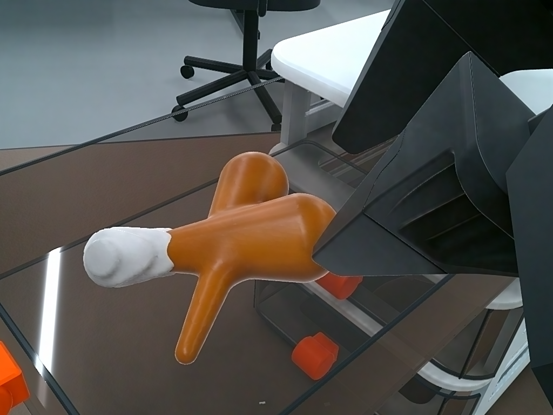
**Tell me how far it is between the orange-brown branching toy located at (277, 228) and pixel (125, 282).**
5.3 cm

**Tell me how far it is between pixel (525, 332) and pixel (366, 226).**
15.0 cm

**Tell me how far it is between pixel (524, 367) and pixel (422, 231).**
22.0 cm

